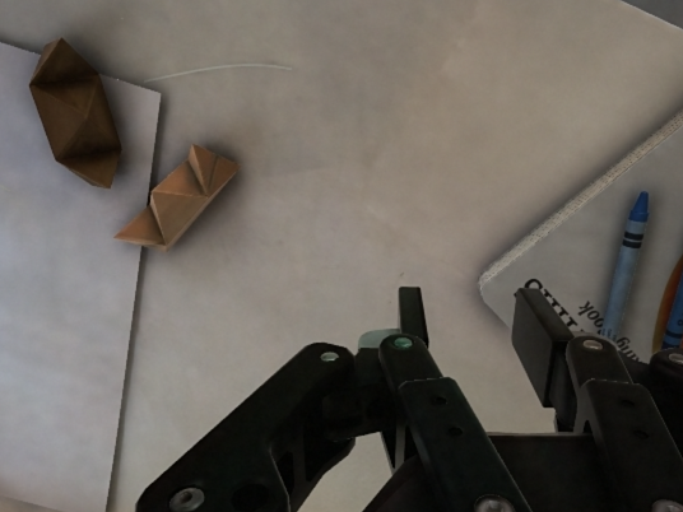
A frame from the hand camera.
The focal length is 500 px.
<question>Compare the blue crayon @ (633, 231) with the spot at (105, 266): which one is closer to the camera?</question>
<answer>It looks like the blue crayon @ (633, 231) is nearer.</answer>
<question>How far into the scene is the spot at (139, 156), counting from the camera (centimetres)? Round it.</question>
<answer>25cm from the camera.</answer>
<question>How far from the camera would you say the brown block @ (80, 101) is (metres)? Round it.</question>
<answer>The depth is 0.23m.</answer>
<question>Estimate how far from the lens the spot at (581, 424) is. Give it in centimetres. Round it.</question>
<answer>Close to 10cm.</answer>
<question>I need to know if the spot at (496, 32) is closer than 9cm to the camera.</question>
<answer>no</answer>
